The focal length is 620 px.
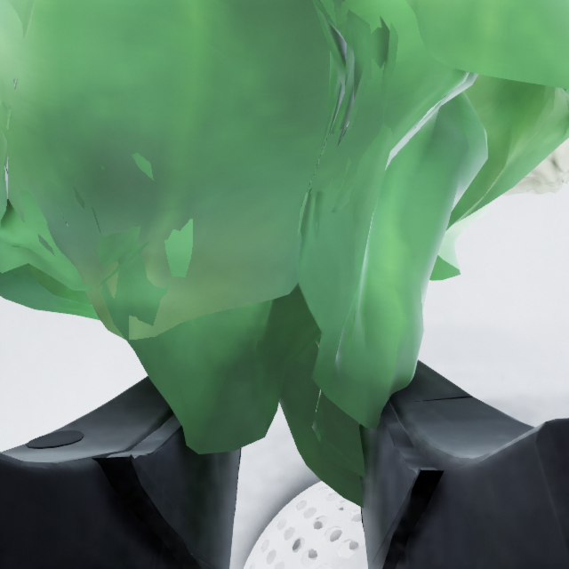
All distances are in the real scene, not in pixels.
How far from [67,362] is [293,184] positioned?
0.179m

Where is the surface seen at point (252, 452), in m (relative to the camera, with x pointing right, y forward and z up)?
(-0.014, 0.269, -0.072)

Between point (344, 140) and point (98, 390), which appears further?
point (98, 390)

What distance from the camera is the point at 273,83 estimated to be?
75mm

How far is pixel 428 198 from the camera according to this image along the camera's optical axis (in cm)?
9.4

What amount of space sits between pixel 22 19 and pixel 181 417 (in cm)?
5.2

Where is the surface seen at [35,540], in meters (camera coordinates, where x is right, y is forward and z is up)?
(-0.019, 0.048, -0.020)

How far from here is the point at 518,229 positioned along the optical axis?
312 mm

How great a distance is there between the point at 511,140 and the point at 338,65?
2.89 inches

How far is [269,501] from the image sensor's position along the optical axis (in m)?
0.276

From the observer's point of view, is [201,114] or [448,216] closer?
[201,114]

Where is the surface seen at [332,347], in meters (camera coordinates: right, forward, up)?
(0.006, 0.078, -0.008)

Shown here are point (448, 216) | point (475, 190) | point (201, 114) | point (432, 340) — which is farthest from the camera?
point (432, 340)

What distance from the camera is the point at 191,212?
0.076 m

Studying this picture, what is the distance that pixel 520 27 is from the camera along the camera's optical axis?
7.5 cm

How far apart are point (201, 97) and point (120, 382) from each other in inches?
7.21

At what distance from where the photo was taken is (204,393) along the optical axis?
0.260 ft

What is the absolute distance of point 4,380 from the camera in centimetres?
22.2

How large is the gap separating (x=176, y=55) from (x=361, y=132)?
0.024 metres

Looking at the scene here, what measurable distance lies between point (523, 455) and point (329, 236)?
4.3cm

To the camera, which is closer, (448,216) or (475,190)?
(448,216)

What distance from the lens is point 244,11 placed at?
75 millimetres

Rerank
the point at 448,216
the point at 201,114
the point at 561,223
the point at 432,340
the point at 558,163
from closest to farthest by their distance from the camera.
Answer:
the point at 201,114 < the point at 448,216 < the point at 558,163 < the point at 432,340 < the point at 561,223
